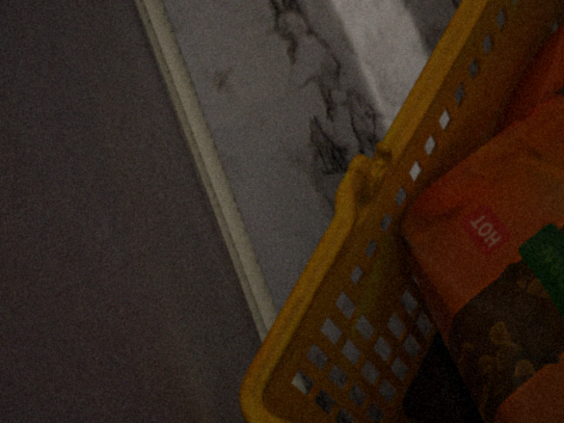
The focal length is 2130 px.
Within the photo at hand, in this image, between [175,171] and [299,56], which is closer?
[175,171]

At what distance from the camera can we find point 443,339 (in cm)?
112.2

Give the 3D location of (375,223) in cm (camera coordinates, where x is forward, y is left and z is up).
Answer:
(109.1, -4.8, -0.6)

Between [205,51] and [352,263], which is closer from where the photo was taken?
[352,263]

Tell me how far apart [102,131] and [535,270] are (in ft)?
0.77

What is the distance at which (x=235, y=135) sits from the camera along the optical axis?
1348 millimetres

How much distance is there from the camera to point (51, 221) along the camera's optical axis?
0.75m

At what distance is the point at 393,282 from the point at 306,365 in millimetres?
95

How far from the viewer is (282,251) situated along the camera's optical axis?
132.0 centimetres

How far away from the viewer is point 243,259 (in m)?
1.33

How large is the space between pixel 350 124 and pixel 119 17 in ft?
0.53

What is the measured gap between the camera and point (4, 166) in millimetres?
684

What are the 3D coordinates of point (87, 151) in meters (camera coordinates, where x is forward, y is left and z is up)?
(0.942, 0.086, 0.026)

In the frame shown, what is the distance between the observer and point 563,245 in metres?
1.10

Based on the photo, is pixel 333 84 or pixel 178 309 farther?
pixel 333 84

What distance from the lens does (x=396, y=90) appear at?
4.406 ft

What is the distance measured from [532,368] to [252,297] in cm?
31.1

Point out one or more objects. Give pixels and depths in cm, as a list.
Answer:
- yellow basket (372,292): 113.4 cm
